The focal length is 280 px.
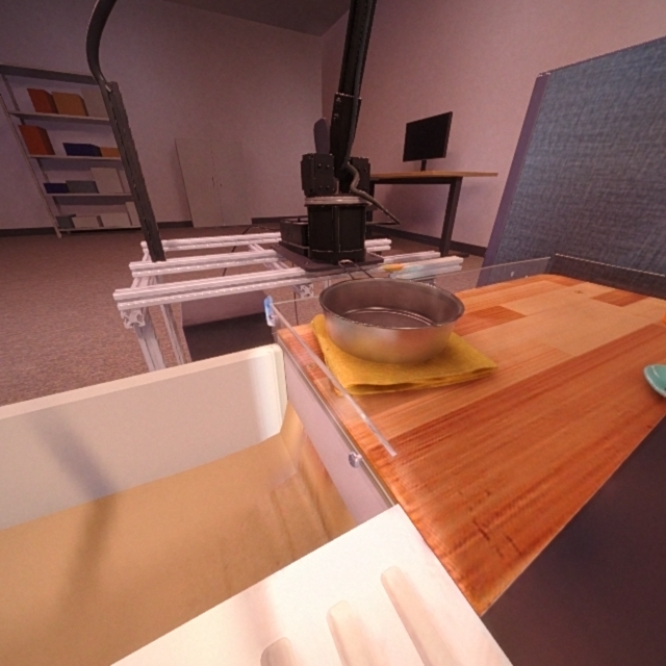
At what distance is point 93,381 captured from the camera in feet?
3.341

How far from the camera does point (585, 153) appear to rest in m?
0.359

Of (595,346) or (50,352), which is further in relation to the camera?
(50,352)

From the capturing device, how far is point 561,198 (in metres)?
0.388

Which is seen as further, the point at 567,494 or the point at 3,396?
the point at 3,396

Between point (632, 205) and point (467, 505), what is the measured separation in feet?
1.420

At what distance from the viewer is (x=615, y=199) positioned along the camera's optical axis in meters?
0.342

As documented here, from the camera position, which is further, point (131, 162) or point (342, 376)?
point (131, 162)

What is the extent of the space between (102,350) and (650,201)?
5.374 feet

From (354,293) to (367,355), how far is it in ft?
0.262

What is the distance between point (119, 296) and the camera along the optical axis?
1.018 feet

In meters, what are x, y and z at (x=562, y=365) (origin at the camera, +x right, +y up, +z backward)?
(0.155, -0.022, -0.189)

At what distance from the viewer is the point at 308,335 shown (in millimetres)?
227

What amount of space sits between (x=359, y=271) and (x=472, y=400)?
12.43 inches

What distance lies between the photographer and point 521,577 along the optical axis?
0.063 m

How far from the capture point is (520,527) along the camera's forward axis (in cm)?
10.0

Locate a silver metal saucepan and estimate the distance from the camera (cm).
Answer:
(402, 324), 22.2 cm

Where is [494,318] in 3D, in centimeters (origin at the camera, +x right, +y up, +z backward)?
(14.7, 1.3, -25.5)
